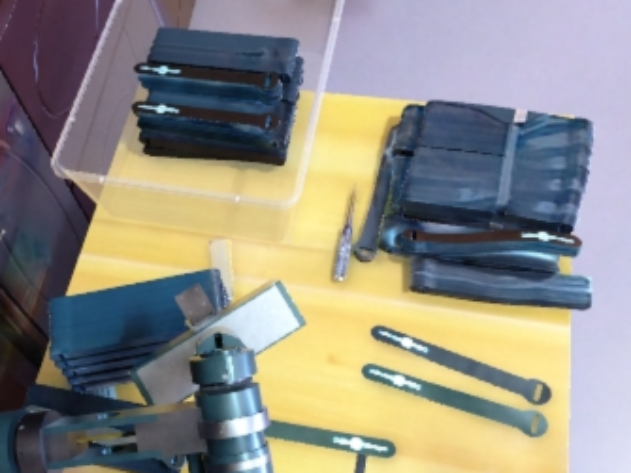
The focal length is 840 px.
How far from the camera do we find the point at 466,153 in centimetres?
103.2

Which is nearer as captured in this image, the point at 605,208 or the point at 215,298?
the point at 215,298

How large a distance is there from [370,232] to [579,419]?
24.58 inches

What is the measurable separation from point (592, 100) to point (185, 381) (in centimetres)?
129.7

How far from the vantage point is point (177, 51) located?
110.8cm

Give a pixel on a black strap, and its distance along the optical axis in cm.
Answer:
(511,385), 96.8 cm

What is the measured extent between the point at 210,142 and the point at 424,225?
292 millimetres

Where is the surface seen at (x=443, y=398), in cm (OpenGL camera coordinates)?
(13.8, -17.6, -96.3)

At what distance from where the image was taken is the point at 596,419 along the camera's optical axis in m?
1.463

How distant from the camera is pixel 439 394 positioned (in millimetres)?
965

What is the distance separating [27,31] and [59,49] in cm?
10.8

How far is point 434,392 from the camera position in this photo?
966mm

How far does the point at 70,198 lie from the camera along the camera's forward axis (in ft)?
4.213

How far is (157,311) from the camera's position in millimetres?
924

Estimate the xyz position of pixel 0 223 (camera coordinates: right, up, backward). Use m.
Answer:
(-0.410, 0.016, -1.061)

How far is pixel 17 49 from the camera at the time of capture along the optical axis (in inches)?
41.32
